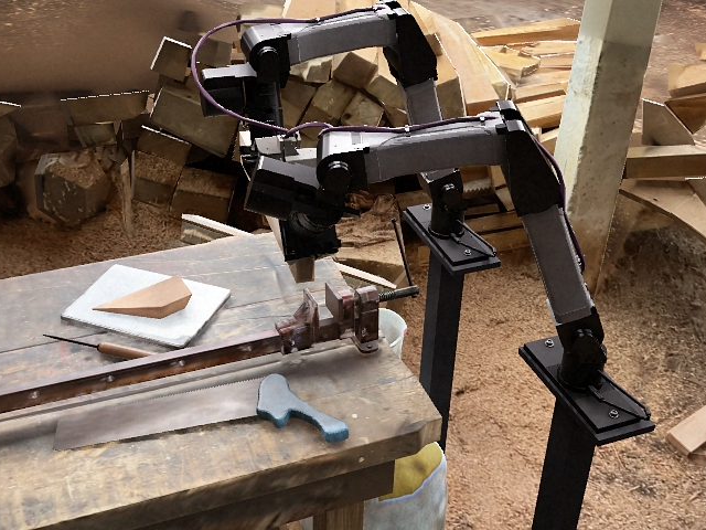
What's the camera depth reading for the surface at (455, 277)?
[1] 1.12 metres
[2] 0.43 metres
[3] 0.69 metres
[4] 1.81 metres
4
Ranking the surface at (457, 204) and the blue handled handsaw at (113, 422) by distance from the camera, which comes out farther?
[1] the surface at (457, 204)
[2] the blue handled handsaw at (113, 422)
1
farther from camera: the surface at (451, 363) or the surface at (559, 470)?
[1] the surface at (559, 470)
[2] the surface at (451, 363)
2
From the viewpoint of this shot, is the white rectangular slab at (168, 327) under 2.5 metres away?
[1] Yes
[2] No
1
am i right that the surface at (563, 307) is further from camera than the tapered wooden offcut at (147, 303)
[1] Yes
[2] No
2
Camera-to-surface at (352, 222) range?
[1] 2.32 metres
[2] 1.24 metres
1
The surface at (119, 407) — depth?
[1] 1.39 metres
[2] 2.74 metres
1
